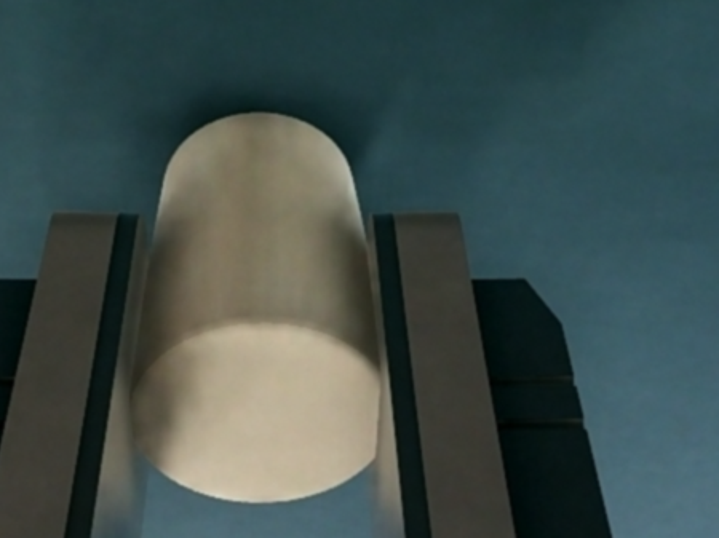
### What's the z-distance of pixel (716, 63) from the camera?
123 mm

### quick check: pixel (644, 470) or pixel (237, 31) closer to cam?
pixel (237, 31)

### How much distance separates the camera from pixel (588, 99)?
125 mm

